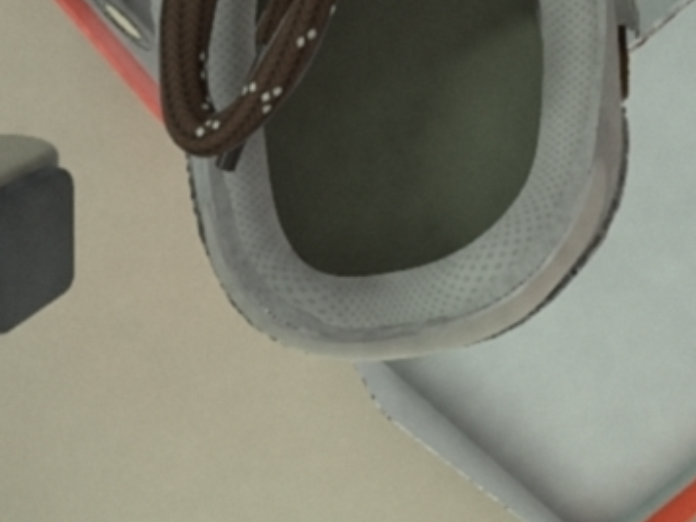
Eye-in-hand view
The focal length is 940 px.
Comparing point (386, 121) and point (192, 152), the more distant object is point (386, 121).
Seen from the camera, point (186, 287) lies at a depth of 0.389m.
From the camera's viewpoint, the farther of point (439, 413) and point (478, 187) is point (439, 413).
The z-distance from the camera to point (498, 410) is 0.329m.
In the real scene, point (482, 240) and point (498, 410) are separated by 0.228m, point to point.
